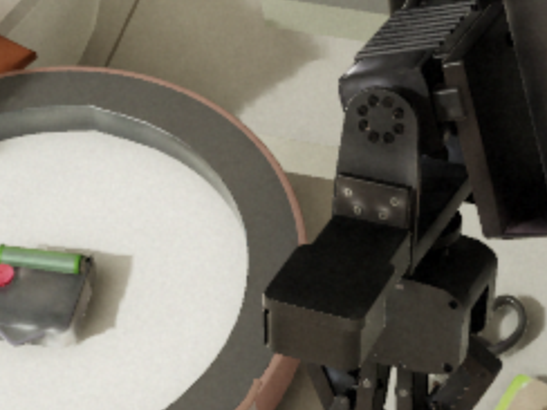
Measured from the camera, pixel 279,332 is 1.05 meters away.
A straight line from pixel 200,173 to pixel 207,292 would be 0.08 meters long.
The camera is separated from pixel 200,173 by 1.41 meters.
From where the picture was taken, pixel 483,339 is about 1.33 meters away.
From the lens, pixel 61,352 is about 1.35 meters away.
